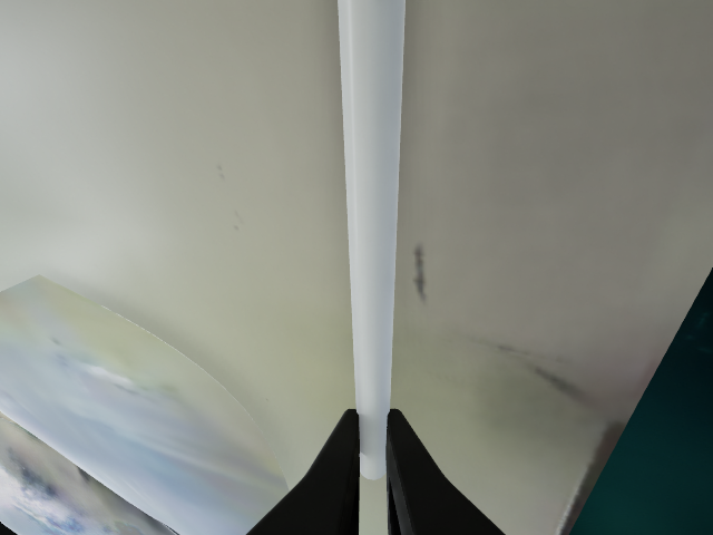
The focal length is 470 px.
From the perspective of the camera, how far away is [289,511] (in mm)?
67

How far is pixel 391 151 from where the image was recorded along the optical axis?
0.207 feet

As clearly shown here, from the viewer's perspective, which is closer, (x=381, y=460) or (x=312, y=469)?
(x=312, y=469)

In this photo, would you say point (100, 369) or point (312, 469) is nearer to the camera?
point (312, 469)

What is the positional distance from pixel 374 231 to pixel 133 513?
1.127ft

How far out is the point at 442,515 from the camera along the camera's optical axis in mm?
66

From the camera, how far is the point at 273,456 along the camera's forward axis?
0.171 metres

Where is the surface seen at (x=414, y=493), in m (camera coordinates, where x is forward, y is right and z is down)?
(0.072, 0.009, 0.034)

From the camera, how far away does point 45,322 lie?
169 millimetres

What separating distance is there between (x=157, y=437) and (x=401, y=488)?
153 mm

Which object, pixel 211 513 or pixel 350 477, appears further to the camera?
pixel 211 513

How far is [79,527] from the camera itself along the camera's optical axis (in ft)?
1.095

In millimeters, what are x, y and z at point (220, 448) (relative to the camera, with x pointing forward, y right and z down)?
(181, -52, 70)

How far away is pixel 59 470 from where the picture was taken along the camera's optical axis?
1.063 feet

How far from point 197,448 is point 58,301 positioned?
0.077 metres

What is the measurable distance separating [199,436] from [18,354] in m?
0.086

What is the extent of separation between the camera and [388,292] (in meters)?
0.080

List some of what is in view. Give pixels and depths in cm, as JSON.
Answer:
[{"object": "thin white rod", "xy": [382, 54], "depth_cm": 5.4}]
